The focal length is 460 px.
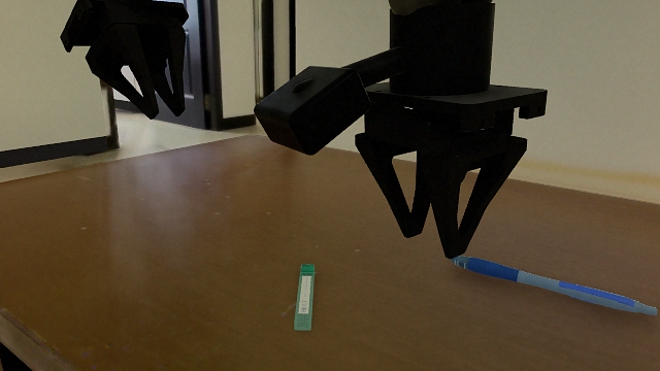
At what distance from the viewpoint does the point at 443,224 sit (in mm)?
263

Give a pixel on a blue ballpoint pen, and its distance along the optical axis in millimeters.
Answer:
(545,283), 334 millimeters

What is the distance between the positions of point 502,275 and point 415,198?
100mm

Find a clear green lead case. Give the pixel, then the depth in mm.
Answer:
[307,290], 319 mm

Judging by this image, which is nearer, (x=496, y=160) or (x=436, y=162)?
(x=436, y=162)

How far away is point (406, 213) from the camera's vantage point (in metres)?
0.305

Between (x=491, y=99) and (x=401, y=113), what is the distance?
0.162 feet

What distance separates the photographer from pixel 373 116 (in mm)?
271

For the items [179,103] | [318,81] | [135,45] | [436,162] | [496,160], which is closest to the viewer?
[318,81]

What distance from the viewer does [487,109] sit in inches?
8.61

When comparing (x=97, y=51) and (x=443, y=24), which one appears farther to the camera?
(x=97, y=51)

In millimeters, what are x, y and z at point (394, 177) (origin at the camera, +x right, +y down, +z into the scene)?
(41, -5, 293)

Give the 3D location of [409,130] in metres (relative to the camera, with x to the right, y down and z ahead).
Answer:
(0.044, -0.030, 0.251)

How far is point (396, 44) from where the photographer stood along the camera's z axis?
24.9 cm

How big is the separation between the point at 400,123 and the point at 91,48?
31.6 centimetres

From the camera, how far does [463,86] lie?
0.241m

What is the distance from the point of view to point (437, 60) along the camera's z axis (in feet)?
0.776

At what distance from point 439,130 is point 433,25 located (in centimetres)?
5.3

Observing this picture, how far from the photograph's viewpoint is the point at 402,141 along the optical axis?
0.254 meters
